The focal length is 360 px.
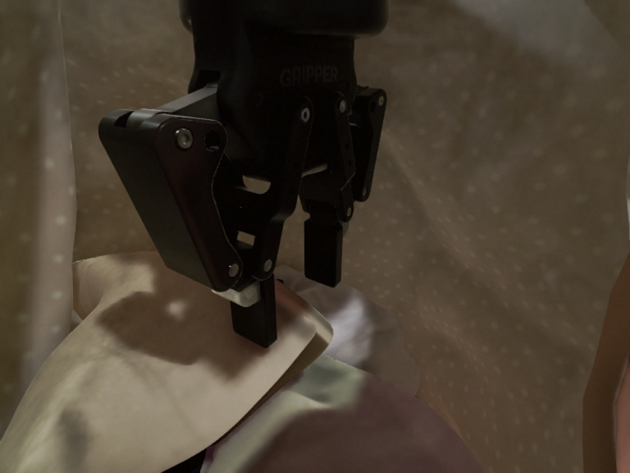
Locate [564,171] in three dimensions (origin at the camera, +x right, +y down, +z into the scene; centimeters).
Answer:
(11.7, -3.1, 17.0)

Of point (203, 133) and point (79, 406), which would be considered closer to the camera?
point (203, 133)

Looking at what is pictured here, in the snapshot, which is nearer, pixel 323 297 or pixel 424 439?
pixel 424 439

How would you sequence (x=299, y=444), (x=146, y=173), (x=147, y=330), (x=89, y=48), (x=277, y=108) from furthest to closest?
(x=89, y=48)
(x=147, y=330)
(x=299, y=444)
(x=277, y=108)
(x=146, y=173)

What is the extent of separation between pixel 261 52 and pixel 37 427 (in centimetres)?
15.3

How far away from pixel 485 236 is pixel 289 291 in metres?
0.126

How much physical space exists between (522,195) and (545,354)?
0.105 metres

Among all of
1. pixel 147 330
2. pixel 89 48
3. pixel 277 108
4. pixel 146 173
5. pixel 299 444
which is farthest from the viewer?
pixel 89 48

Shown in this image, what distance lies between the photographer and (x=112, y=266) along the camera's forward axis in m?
0.207

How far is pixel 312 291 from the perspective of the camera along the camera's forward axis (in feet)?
0.867

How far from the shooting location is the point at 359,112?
0.591 ft

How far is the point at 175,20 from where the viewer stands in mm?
228

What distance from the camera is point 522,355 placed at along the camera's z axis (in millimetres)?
233

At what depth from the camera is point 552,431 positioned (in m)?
0.208

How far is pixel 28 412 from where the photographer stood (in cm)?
14.1

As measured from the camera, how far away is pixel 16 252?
0.159 meters

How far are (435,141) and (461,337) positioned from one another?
0.510 ft

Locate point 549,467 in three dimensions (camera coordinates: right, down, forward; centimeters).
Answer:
(13.1, 12.9, 20.3)

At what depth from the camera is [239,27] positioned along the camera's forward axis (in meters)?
0.104

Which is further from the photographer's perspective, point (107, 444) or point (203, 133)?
point (107, 444)

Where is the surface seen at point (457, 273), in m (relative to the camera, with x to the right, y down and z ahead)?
(0.111, 0.029, 0.283)

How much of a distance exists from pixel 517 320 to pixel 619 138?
13.0 centimetres

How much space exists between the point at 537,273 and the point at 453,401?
0.147 meters
